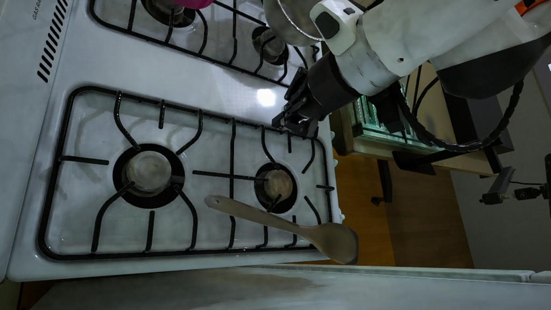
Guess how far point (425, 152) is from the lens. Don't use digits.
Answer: one hundred thirteen centimetres
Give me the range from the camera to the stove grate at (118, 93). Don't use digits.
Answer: thirty-nine centimetres
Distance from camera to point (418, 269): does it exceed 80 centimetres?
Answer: no
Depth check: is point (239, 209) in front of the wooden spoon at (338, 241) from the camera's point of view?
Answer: yes
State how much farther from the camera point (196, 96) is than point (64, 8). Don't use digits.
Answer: eleven centimetres
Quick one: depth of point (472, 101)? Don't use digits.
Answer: one hundred thirty-four centimetres
